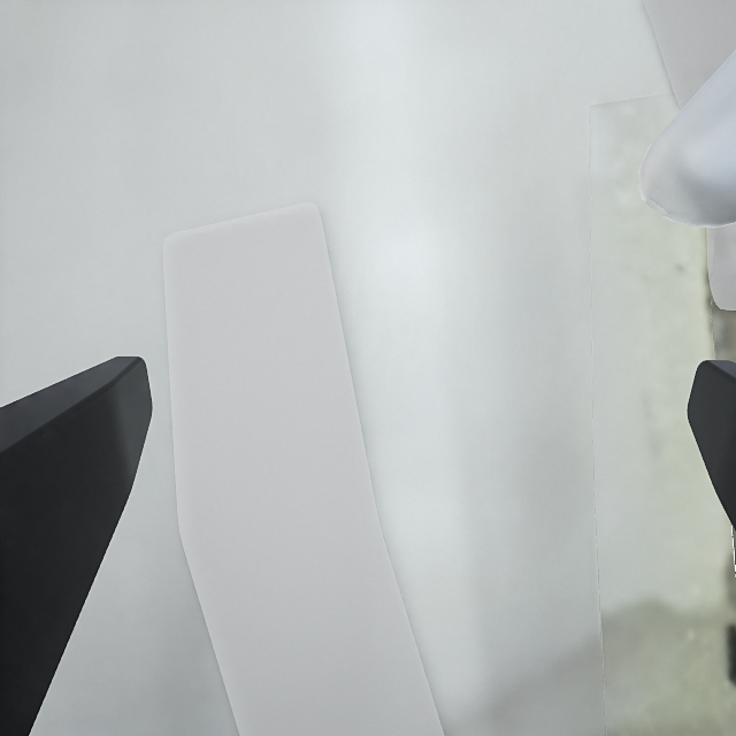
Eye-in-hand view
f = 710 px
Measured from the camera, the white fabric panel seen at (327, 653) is 25.4 cm away.
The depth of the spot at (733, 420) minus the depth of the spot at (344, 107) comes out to -19.7 cm.
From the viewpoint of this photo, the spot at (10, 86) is 29.6 cm away.
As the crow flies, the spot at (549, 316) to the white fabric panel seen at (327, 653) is 15.2 cm.
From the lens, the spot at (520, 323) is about 28.0 cm away.
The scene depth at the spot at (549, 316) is 28.1 cm.
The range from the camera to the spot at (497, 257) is 28.5 cm.
